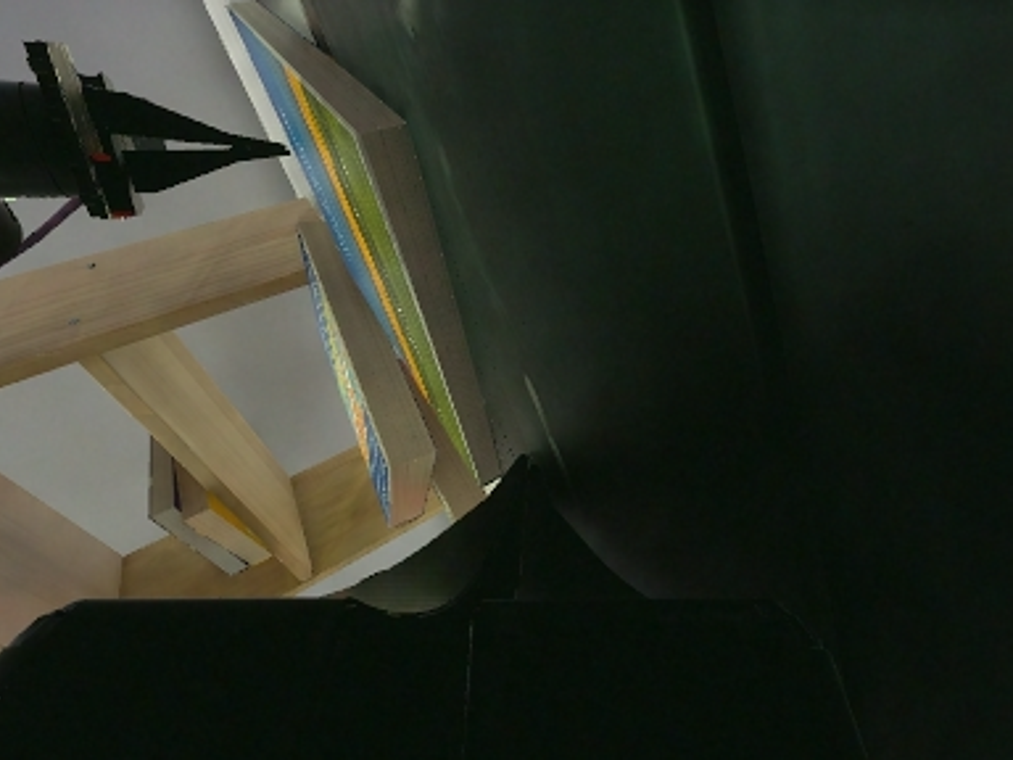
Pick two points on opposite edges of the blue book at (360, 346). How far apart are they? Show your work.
Actual size ≈ 22.5 cm
Opposite edges: (316, 222), (421, 514)
Apparent size = sqrt((421 - 316)^2 + (514 - 222)^2) = 310 px
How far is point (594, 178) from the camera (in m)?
0.048
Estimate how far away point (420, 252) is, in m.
0.119
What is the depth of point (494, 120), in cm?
6.2
